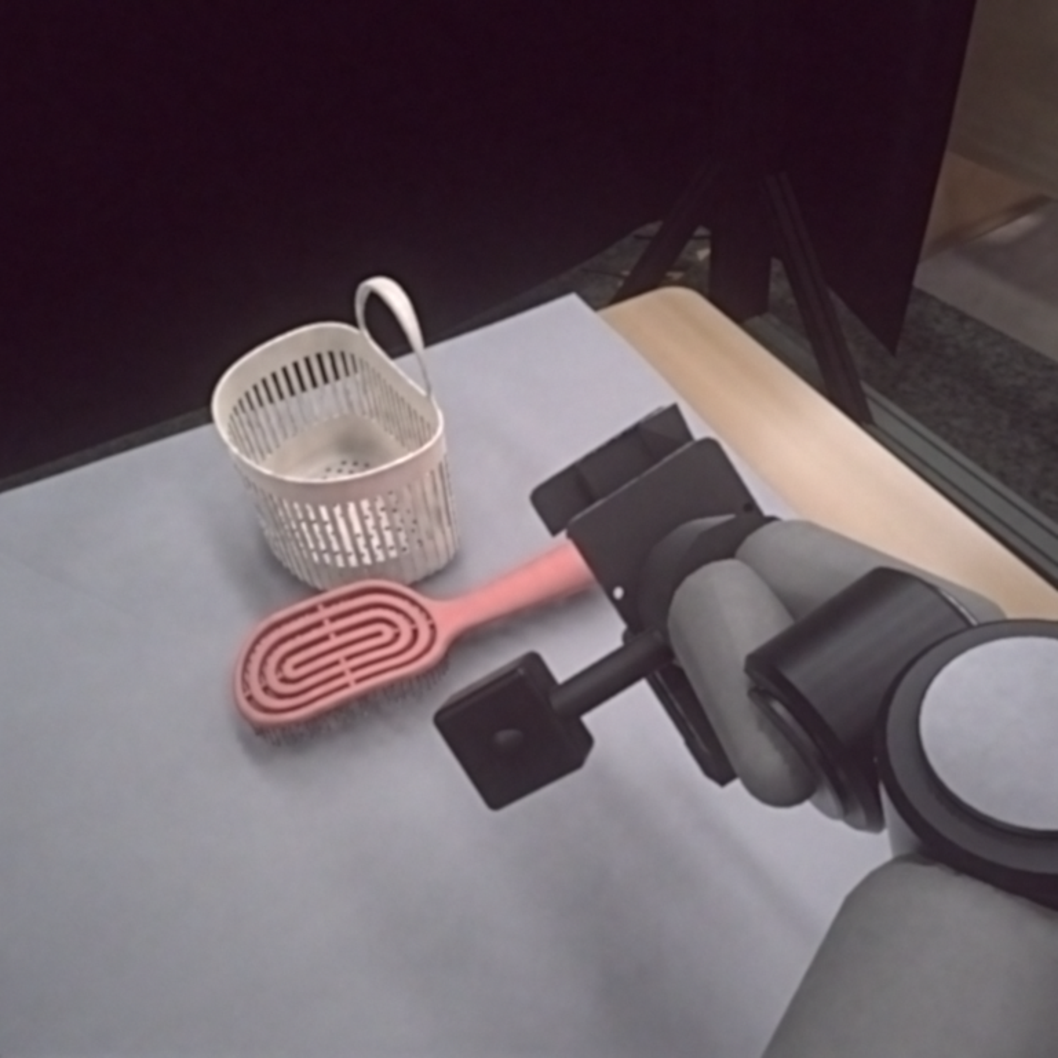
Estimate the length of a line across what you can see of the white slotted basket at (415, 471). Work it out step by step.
Actual span: about 12.2 cm
Edges: (248, 495), (439, 409)
Span in pixels = sqrt((439 - 248)^2 + (495 - 409)^2) = 209 px
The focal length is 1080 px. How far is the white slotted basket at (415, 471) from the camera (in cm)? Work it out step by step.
Depth = focal length * actual span / span in pixels = 1080 * 12.2 / 209 = 63.0 cm
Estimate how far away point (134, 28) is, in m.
1.47
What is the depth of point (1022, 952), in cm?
20.0
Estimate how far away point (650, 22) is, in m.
1.90
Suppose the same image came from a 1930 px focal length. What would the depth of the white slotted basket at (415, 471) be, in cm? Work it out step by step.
Depth = focal length * actual span / span in pixels = 1930 * 12.2 / 209 = 112.7 cm
